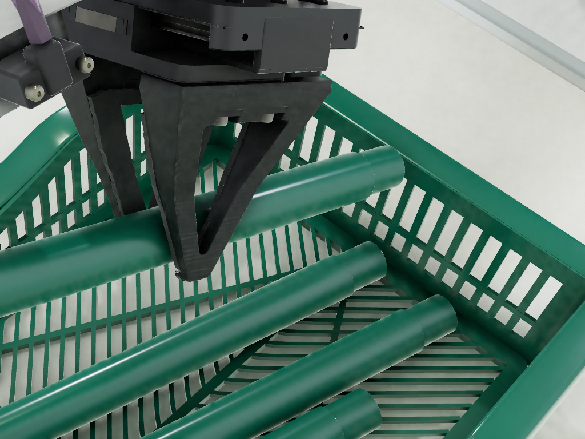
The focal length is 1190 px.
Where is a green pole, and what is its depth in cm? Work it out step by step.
Position in the image: (23, 270)
Edges: (69, 231), (88, 289)
Size in the image = sqrt((88 - 69)^2 + (289 - 231)^2) = 61 px
Actual size: about 2.0 cm
Distance from the camera = focal length * actual size / size in the image = 1190 * 2.0 / 61 = 39.0 cm
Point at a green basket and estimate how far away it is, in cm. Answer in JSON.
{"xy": [517, 400], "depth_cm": 45.3}
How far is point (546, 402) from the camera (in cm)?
45.4
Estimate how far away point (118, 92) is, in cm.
41.0
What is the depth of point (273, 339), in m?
0.53
